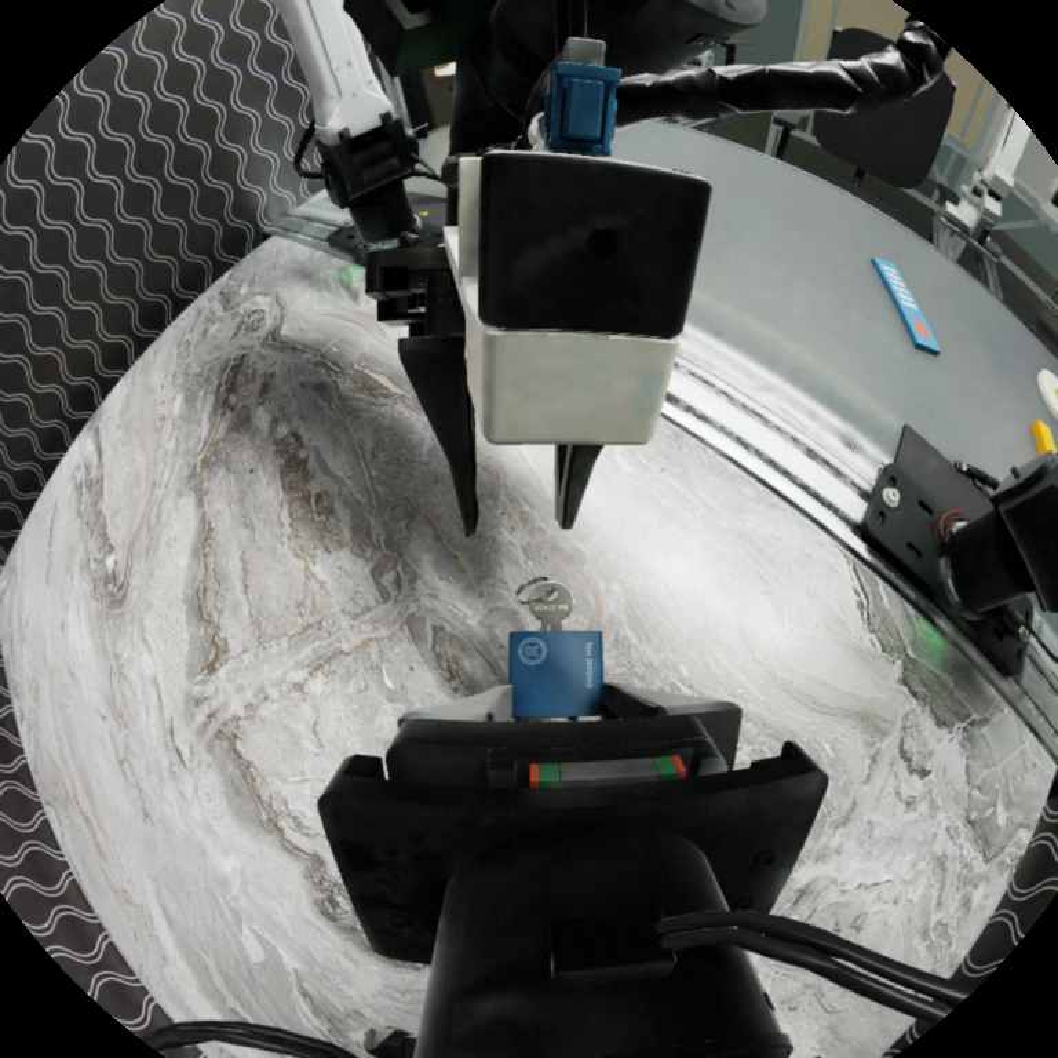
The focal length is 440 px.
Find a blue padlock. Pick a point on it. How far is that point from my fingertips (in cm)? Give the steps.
Where the fingertips would meet: pixel (556, 701), depth ≈ 16.8 cm
Blue padlock: pixel (571, 660), depth ≈ 16.4 cm
Ahead = object depth − fingertip depth = 16.4 − 16.8 = -0.4 cm
Right of the fingertips ≈ 0.5 cm
Down from the fingertips ≈ -1.8 cm
Straight-line distance = √(ahead² + right² + down²) = √((-0.4)² + 0.5² + (-1.8)²) = 1.9 cm
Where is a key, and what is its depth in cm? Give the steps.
Location: (565, 595)
Edge pixels: (533, 615), (567, 585)
Size in the image = √((567 − 533)² + (615 − 585)²) = 45 px
Actual size ≈ 1.9 cm
Distance = focal length × actual size ÷ size in the image = 440 × 1.9 ÷ 45 = 18.6 cm
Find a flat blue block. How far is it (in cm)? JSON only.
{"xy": [896, 287], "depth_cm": 31.5}
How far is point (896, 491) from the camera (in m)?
0.227
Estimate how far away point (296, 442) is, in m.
0.307
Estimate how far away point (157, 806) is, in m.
0.206
